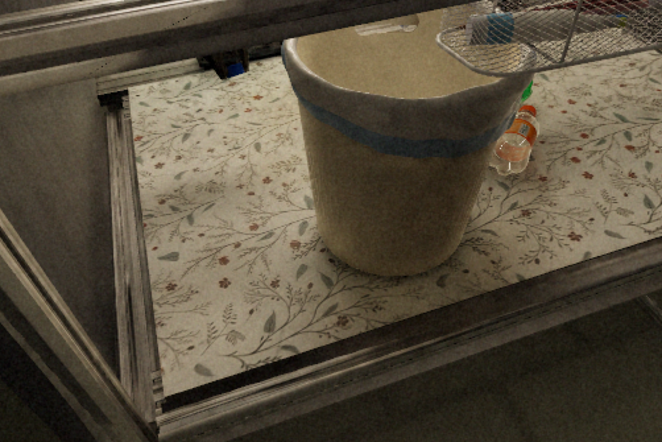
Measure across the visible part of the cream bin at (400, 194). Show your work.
Actual size ~ 21.4 cm
Edges: (309, 181), (470, 215)
Apparent size = sqrt((470 - 309)**2 + (215 - 181)**2) = 165 px
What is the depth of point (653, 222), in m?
0.75
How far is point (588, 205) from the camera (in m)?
0.78
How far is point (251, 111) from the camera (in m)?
0.99
